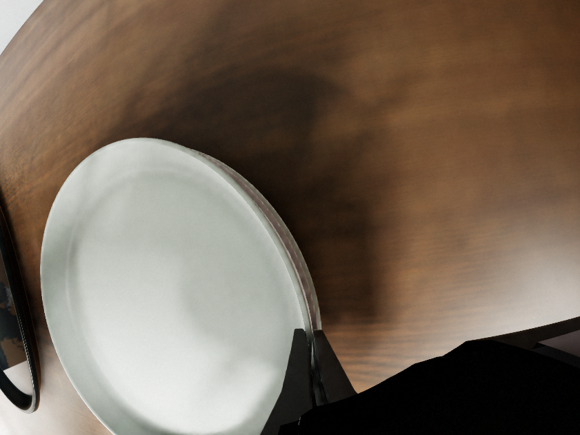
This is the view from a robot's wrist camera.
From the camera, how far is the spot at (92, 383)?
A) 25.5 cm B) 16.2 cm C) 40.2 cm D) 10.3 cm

B) 16.2 cm

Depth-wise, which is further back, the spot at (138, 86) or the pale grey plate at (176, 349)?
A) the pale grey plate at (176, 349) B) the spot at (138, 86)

B) the spot at (138, 86)

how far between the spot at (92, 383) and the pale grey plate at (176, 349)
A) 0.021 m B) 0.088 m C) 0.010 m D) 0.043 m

B) 0.088 m

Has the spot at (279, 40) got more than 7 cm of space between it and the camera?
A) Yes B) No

A) Yes

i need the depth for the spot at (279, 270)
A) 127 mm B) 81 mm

A) 127 mm

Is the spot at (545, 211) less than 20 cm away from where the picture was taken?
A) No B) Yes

B) Yes

